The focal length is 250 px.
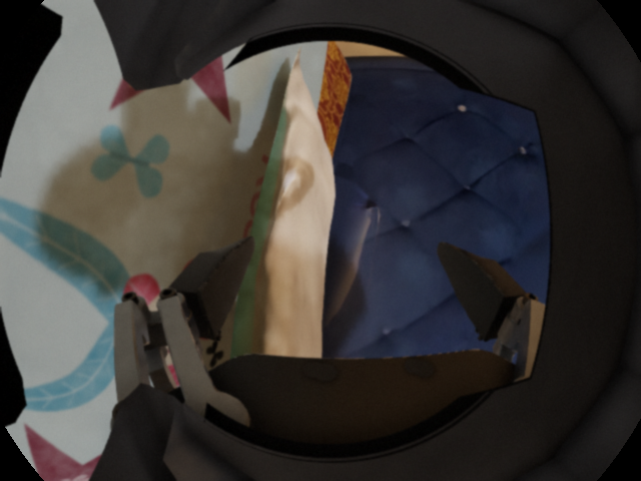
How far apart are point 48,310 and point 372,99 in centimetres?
91.4

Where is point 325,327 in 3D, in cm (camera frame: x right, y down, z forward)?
(1.1, 20.2, 56.7)

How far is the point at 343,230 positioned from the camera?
62.9cm

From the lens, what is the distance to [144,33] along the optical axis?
10mm

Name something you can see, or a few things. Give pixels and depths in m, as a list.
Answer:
- cream pillow [286,262]: 0.204 m

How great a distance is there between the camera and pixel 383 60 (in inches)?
31.61

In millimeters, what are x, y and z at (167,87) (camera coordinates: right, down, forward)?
(-147, -147, 180)

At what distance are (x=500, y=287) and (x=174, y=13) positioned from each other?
0.101 m

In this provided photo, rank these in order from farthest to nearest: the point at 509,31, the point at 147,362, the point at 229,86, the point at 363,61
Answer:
the point at 363,61
the point at 229,86
the point at 147,362
the point at 509,31

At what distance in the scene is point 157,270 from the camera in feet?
0.689

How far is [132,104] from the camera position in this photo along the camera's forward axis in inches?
6.01

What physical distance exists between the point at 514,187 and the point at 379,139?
431 mm

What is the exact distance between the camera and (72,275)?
0.414 feet

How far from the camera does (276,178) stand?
215mm

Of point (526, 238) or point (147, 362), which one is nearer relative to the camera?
point (147, 362)

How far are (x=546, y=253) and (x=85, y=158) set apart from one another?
85.4 centimetres

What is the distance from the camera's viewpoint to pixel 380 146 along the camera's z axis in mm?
712

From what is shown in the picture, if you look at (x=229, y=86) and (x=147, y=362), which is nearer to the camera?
(x=147, y=362)
